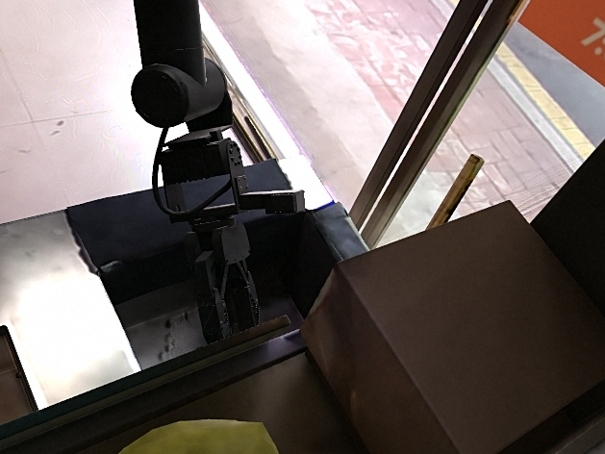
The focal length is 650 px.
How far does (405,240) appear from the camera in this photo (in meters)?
0.514

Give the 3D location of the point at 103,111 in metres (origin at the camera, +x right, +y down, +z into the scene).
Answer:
(-0.628, -0.369, 2.145)

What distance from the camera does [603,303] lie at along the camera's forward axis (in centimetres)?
53.9

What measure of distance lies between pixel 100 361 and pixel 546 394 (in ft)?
1.878

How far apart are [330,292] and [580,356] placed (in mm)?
205

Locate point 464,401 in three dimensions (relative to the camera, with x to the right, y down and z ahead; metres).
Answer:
(0.113, 0.122, 0.440)

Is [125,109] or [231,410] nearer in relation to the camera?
[231,410]

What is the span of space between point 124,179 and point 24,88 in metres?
0.451

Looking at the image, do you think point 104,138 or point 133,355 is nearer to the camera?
point 133,355

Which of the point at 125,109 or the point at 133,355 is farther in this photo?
the point at 125,109

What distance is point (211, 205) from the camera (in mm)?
1022

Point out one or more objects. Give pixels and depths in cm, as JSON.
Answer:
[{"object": "dark teal cutting board", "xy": [188, 361], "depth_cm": 48.1}, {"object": "brown cardboard box", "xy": [488, 314], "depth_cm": 49.1}, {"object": "brown wooden stick", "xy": [471, 163], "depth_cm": 134.2}]

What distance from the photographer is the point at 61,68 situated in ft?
7.235

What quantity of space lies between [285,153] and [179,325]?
1.230m

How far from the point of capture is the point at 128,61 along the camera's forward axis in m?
2.310

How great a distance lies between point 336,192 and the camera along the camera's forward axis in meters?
2.387

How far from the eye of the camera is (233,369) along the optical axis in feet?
1.805

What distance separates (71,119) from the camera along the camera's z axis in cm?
209.0
